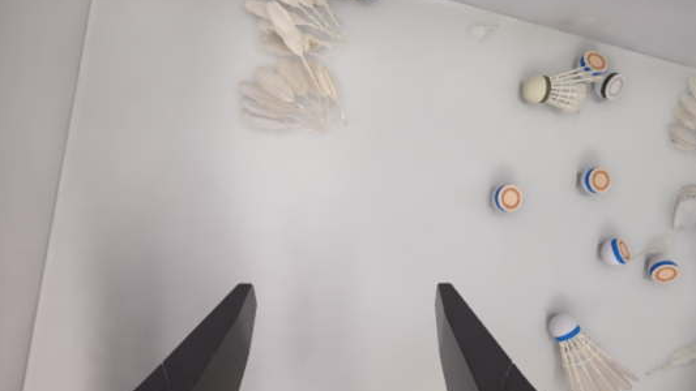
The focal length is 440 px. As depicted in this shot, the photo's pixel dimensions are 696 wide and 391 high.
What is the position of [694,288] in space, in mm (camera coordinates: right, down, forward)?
(392, 106, 481)

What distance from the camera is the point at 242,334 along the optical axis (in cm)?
12.4

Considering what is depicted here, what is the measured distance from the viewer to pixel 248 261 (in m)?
0.39

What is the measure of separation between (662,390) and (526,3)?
44.0cm

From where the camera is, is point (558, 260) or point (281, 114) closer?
point (281, 114)

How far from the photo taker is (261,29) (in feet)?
1.29

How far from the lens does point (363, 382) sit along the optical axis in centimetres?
40.9

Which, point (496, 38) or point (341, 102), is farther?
point (496, 38)

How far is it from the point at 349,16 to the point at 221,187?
0.641ft

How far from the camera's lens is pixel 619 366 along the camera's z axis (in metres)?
0.40

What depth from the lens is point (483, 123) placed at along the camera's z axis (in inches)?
17.22

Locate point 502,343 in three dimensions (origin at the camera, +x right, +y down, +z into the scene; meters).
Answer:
(0.155, 0.149, 0.437)

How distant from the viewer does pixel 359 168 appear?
41.3 cm

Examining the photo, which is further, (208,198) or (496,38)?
(496,38)

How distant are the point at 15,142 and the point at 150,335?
7.00 inches

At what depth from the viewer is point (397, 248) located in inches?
16.50

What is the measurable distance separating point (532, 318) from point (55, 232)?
17.28 inches
